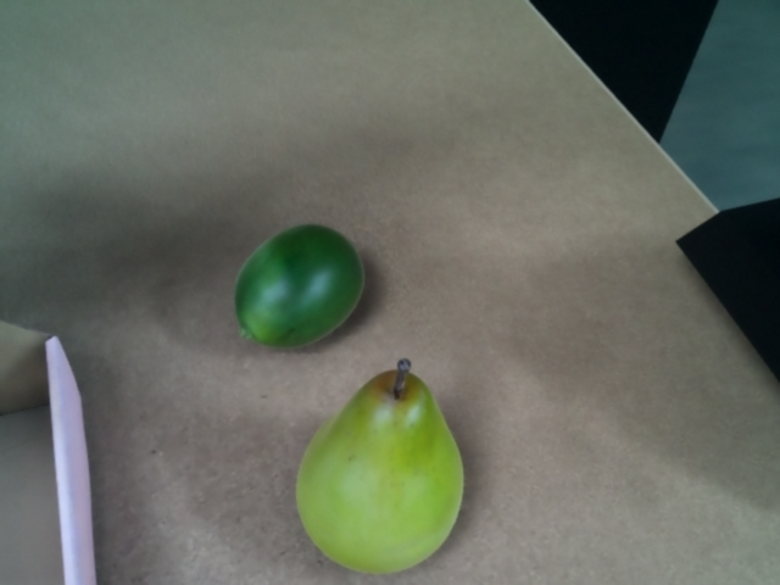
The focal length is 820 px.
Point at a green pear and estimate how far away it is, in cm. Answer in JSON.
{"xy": [390, 500], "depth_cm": 33.0}
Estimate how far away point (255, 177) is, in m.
0.535
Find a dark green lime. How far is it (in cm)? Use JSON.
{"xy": [315, 278], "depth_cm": 41.4}
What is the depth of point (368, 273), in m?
0.487
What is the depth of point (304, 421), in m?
0.420
